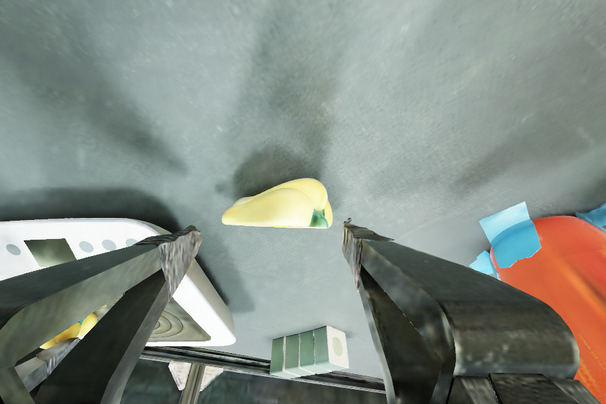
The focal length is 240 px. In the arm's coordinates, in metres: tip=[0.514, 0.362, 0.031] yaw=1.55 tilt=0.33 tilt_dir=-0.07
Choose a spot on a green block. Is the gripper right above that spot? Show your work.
Green block: at (331, 342)
Where the gripper would land: (272, 225)
Error right in the image ~ 0.054 m
Error up in the image ~ -0.231 m
Image right, in the arm's axes = (cos(yaw), sin(yaw)) = (cos(1.55), sin(1.55)) = (0.021, 1.000)
Image up, in the arm's axes = (-sin(yaw), cos(yaw)) = (-1.000, 0.021)
Move = error right * image right + error up * image up = 0.054 * (0.021, 1.000) + (-0.231) * (-1.000, 0.021) = (0.232, 0.049) m
Target = tip + move = (0.514, 0.362) + (0.232, 0.049) = (0.746, 0.411) m
Length of the move = sqrt(0.232**2 + 0.049**2) = 0.237 m
Lined up (within 0.02 m)? 0.237 >= 0.02, so no
